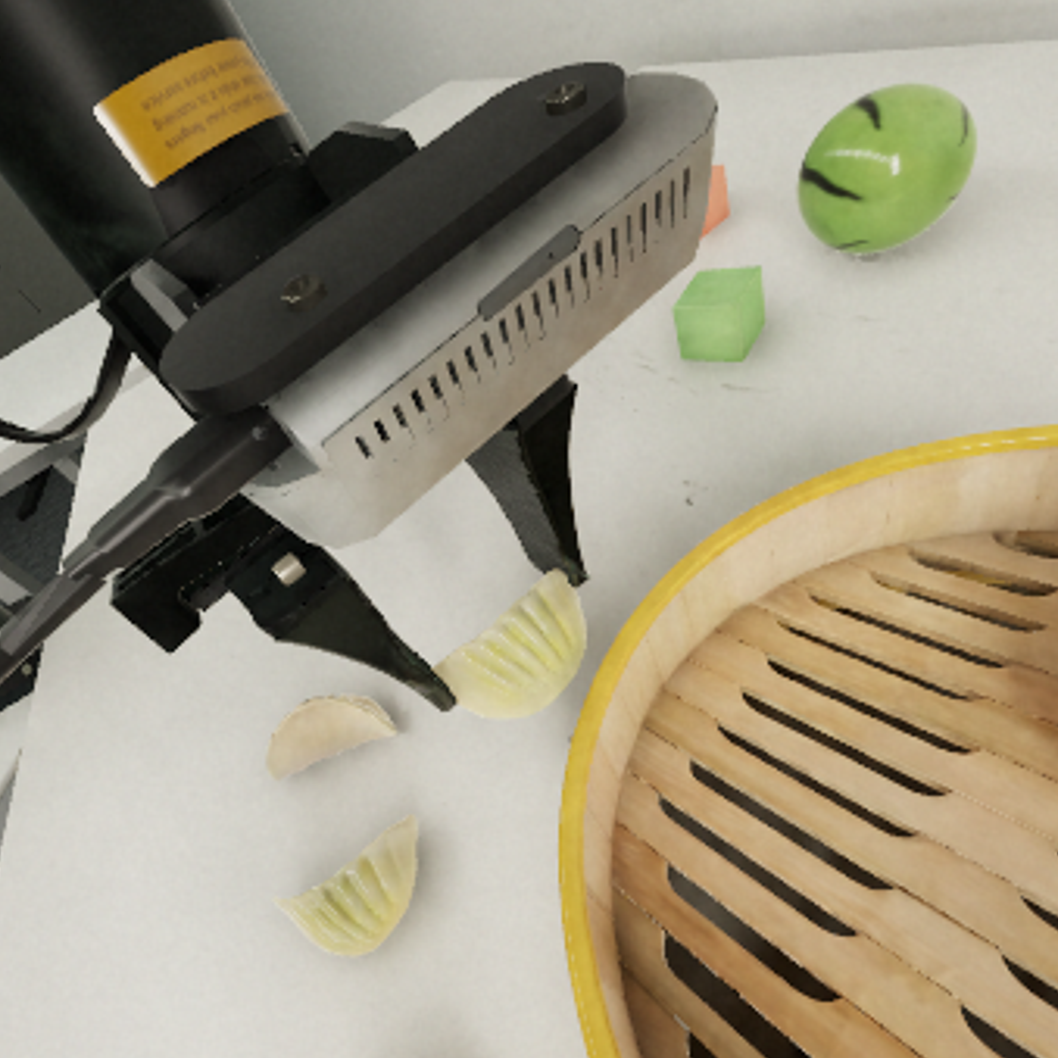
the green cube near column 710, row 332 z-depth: 12.8 inches.
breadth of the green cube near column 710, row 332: 1.8 inches.
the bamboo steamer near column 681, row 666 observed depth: 7.9 inches.
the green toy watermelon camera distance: 11.9 inches.
